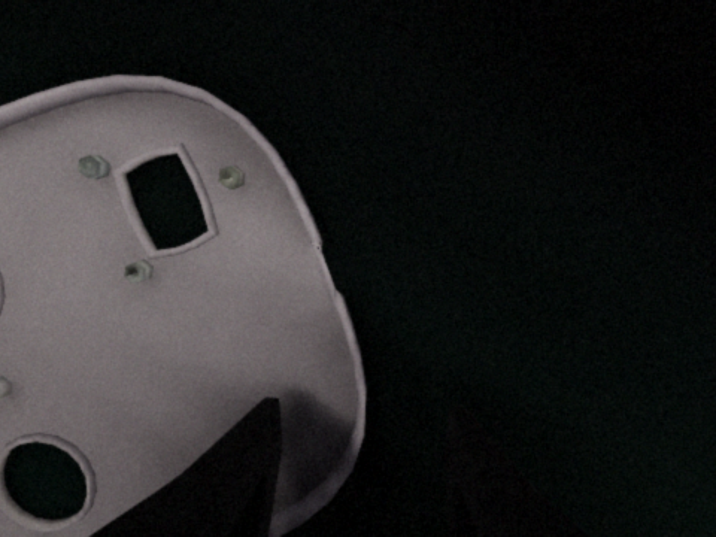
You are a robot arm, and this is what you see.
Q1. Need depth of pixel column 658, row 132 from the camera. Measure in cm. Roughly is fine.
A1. 11

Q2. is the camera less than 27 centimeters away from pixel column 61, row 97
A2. Yes

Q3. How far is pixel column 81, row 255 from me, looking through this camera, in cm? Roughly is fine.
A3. 12

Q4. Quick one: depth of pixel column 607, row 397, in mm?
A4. 119

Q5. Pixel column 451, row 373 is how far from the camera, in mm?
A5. 120

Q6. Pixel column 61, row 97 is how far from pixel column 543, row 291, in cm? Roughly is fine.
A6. 11

